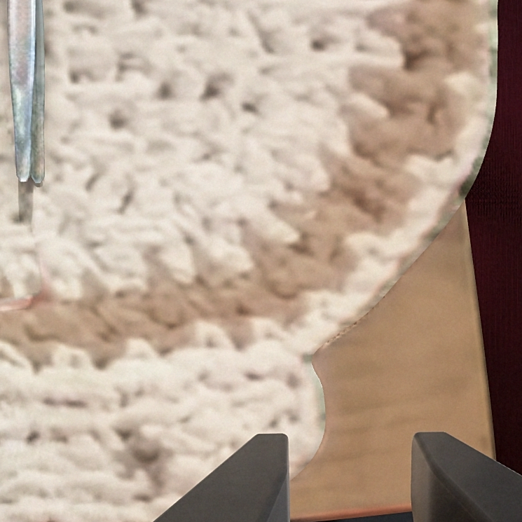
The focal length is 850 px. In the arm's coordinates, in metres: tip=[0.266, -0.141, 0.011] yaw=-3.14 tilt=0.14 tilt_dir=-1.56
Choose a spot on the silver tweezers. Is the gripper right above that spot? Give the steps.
Silver tweezers: at (27, 140)
Where the gripper would land: (320, 318)
Offset right in the image: about -0.070 m
Offset up in the image: about 0.046 m
Image right, in the arm's axes = (cos(yaw), sin(yaw)) = (cos(-3.14), sin(-3.14)) = (-1.000, -0.002)
Image up, in the arm's axes = (-sin(yaw), cos(yaw)) = (0.002, -1.000)
Move = offset right * image right + offset up * image up = -0.070 * (-1.000, -0.002) + 0.046 * (0.002, -1.000) = (0.070, -0.046) m
Target = tip + move = (0.266, -0.141) + (0.070, -0.046) = (0.336, -0.187) m
Length of the move = sqrt(0.070^2 + (-0.046)^2) = 0.084 m
Lined up (within 0.02 m)? 0.084 >= 0.02, so no
